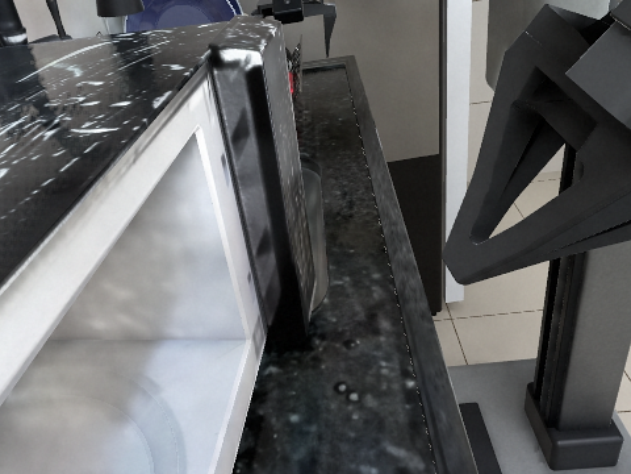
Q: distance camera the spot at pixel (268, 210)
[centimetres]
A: 42.6
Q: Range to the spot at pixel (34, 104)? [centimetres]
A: 30.1
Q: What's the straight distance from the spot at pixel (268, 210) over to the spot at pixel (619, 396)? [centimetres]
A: 140.5
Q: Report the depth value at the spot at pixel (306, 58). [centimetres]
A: 130.9
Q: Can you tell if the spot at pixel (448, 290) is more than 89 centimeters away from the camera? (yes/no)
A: Yes.
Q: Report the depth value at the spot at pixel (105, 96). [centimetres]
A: 29.7
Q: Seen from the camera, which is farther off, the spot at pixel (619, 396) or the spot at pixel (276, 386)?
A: spot at pixel (619, 396)
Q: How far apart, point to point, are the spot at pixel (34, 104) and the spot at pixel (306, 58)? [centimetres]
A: 107.5
